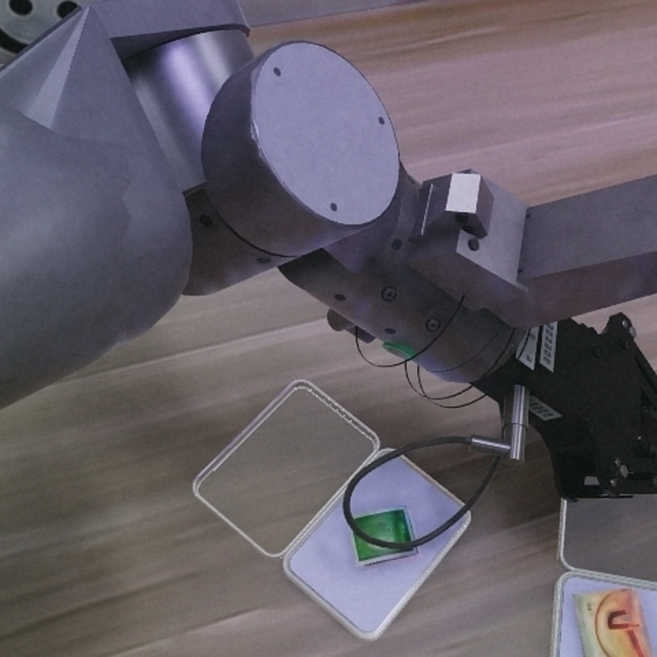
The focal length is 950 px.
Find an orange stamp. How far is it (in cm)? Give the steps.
Pixel: (622, 635)
Opposite edges: (587, 632), (645, 621)
Size in the image = √((645 − 587)² + (632 − 621)²) = 59 px
Actual size ≈ 2.9 cm
Distance = focal length × actual size ÷ size in the image = 950 × 2.9 ÷ 59 = 46.7 cm
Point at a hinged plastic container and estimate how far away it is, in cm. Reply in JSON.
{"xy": [304, 427], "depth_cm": 48.5}
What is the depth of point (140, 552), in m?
0.445
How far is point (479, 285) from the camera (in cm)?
33.2
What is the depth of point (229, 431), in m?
0.480
